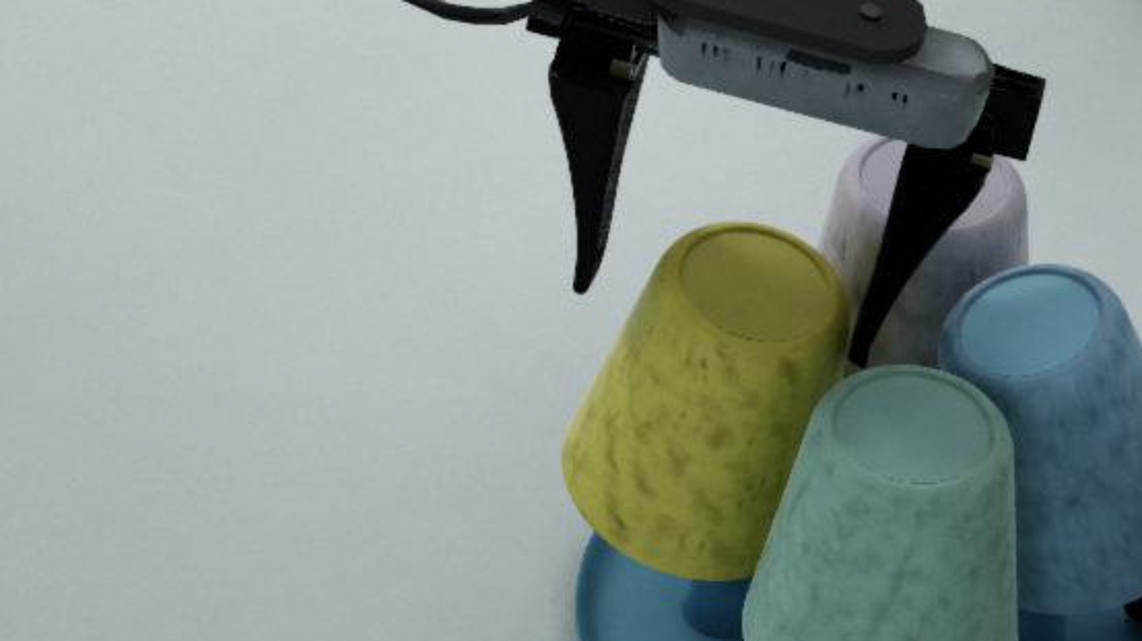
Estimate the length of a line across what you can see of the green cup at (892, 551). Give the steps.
Physical size ≈ 7.2 cm
Opposite edges: (762, 551), (1016, 551)
Apparent size = 1016 - 762 = 254 px
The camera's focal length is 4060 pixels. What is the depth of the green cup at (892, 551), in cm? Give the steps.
Depth = focal length * physical size / apparent size = 4060 * 7.2 / 254 = 115.1 cm
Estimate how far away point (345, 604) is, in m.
1.25
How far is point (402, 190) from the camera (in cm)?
139.9
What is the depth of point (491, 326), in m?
1.35
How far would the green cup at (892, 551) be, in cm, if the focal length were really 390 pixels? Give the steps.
Depth = focal length * physical size / apparent size = 390 * 7.2 / 254 = 11.1 cm
